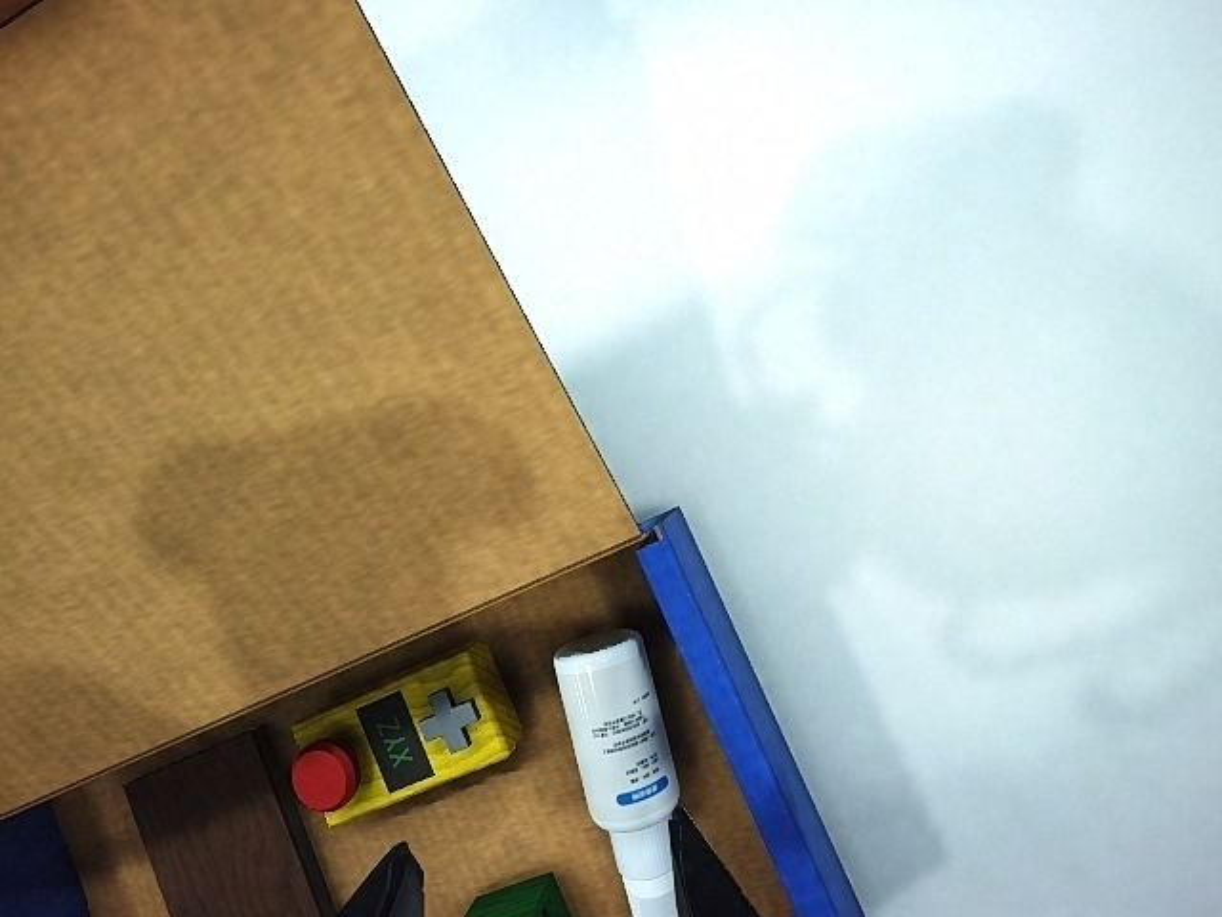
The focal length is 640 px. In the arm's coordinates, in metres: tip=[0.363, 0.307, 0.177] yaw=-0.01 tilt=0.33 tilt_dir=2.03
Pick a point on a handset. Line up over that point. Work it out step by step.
Handset: at (432, 721)
Going straight down, the gripper lands at: (641, 652)
Error right in the picture: about -0.071 m
Error up in the picture: about -0.016 m
Picture right, in the arm's axes = (cos(yaw), sin(yaw)) = (cos(-0.01), sin(-0.01)) = (1.000, -0.010)
Picture up, in the arm's axes = (-sin(yaw), cos(yaw)) = (0.010, 1.000)
Move = error right * picture right + error up * picture up = -0.071 * (1.000, -0.010) + (-0.016) * (0.010, 1.000) = (-0.071, -0.015) m
Target = tip + move = (0.363, 0.307) + (-0.071, -0.015) = (0.292, 0.292) m
Length of the move = sqrt((-0.071)^2 + (-0.015)^2) = 0.073 m
Lined up before the move (within 0.02 m)? 0.073 >= 0.02, so no
